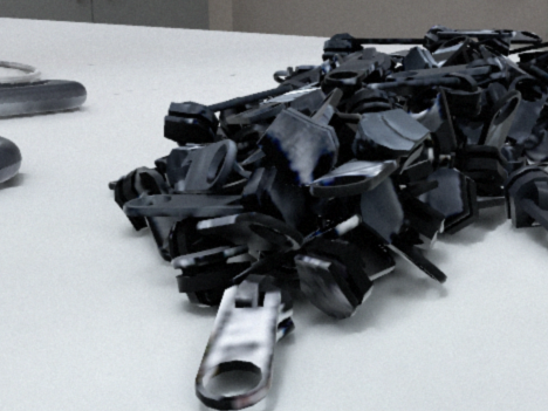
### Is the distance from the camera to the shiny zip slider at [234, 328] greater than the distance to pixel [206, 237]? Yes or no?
No

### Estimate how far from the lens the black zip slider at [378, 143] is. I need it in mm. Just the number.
155

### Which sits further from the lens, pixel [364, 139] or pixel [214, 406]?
pixel [364, 139]

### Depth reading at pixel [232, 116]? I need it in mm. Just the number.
229

